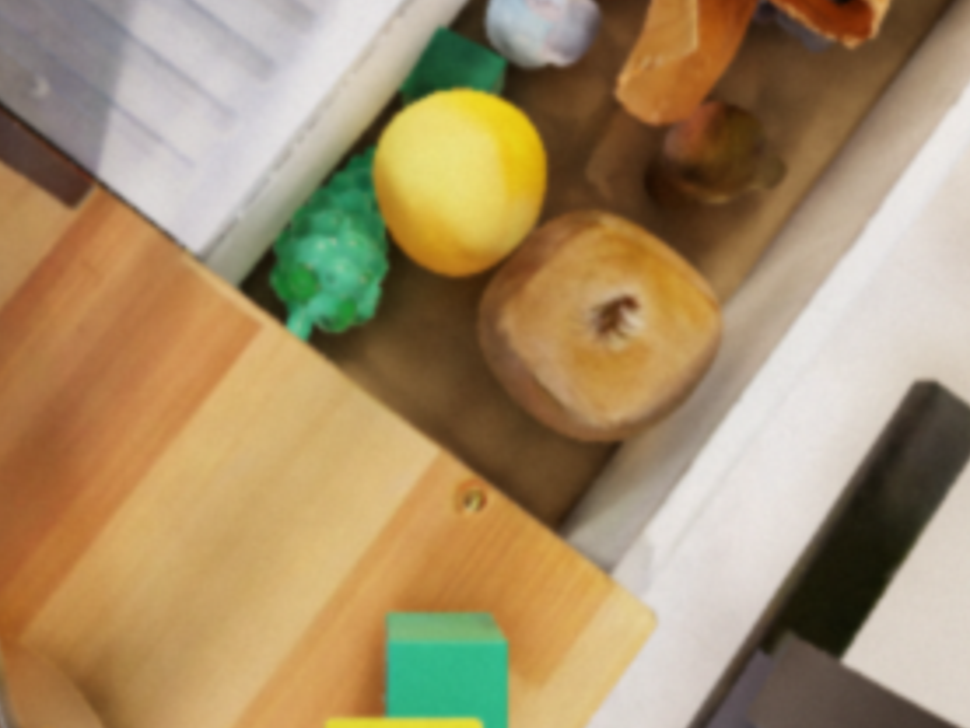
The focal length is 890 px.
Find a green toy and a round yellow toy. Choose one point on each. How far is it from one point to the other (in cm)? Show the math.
Green toy: at (330, 274), depth ≈ 30.6 cm
Round yellow toy: at (463, 197), depth ≈ 29.0 cm
Gap in the image plane ≈ 5.0 cm
Depth gap = 30.6 - 29.0 = 1.6 cm
Distance = √(gap in the image plane² + depth gap²) = √(5.0² + 1.6²) = 5.2 cm
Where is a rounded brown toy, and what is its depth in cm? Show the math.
Position in the image: (590, 362)
Opposite edges: (518, 249), (679, 409)
Apparent size = √((679 - 518)² + (409 - 249)²) = 227 px
Real size ≈ 7.3 cm
Distance from the camera = focal length · real size / apparent size = 890 · 7.3 / 227 = 28.6 cm
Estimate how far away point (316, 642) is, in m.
0.242
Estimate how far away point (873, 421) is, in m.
0.834
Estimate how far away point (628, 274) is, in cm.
28.3
